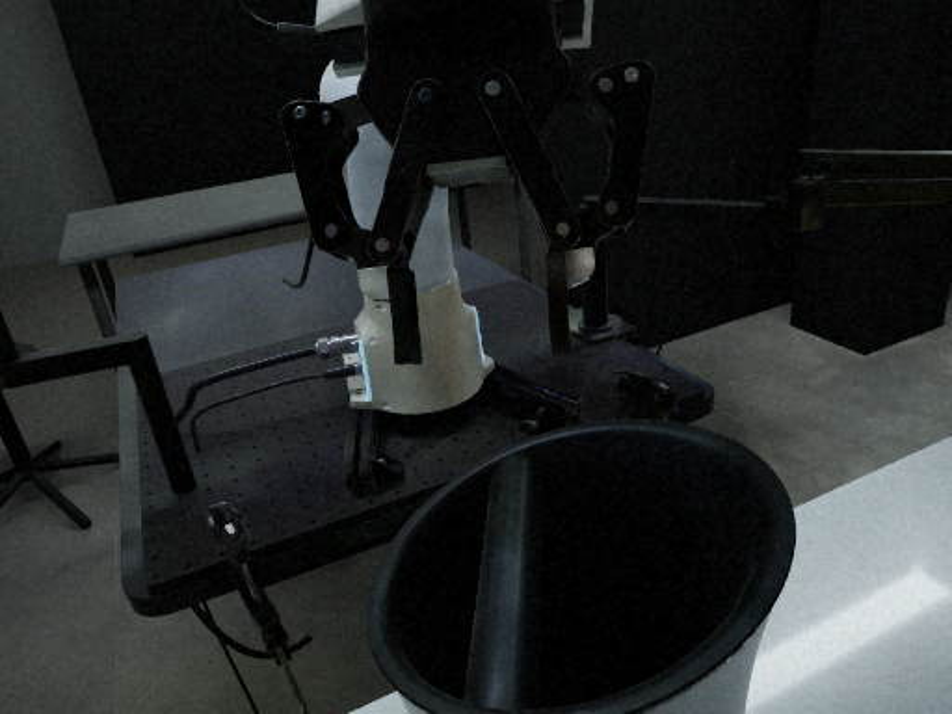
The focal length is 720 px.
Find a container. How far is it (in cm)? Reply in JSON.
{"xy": [687, 547], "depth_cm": 33.5}
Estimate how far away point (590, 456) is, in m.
0.361
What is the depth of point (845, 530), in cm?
50.8
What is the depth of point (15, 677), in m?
1.574
